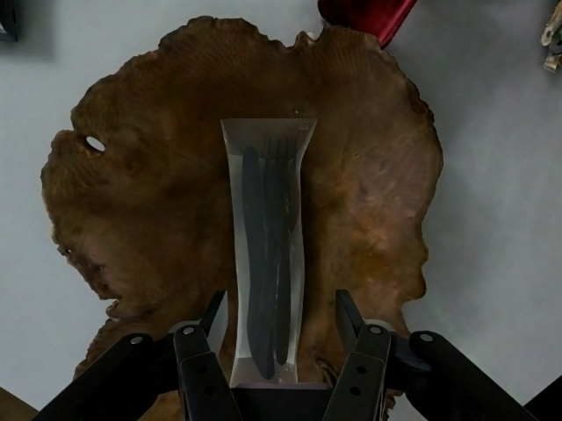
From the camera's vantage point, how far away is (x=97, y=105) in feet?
0.493

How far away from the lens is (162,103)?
0.524 ft

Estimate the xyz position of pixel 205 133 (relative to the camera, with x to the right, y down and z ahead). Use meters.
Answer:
(-0.047, -0.048, 0.174)

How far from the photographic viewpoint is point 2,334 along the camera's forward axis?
23.1cm

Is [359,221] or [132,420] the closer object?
[132,420]

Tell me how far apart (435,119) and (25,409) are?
1.618 metres

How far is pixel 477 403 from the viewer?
0.266 ft

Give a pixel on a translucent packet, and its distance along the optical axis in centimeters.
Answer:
(262,320), 19.3 centimeters

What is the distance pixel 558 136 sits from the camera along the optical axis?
22.0 cm

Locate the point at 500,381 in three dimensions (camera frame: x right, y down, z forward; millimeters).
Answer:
(205, 160, 262)

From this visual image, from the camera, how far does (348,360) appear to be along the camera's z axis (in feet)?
0.305

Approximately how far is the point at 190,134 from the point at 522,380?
36.0cm

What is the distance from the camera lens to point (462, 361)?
9.6 centimetres

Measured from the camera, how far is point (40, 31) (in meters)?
0.191

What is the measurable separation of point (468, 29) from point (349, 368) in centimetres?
24.1

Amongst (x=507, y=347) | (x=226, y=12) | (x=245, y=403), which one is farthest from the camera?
(x=507, y=347)

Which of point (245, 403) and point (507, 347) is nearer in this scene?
point (245, 403)

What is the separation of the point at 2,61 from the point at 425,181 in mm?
294
